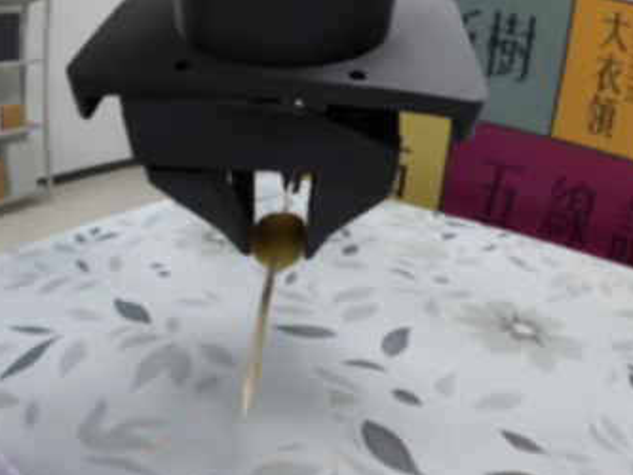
In terms of distance to the camera, between the olive at pixel (268, 232) and the wooden skewer at pixel (253, 369) the larger belongs to the olive.
Comparing the surface at (278, 204) and the surface at (223, 249), the smaller distance from the camera belongs to the surface at (223, 249).
The surface at (232, 437) has a depth from the camera of 16.6 centimeters.
Between the surface at (337, 236) and the surface at (4, 369), the lens is nearest to the surface at (4, 369).
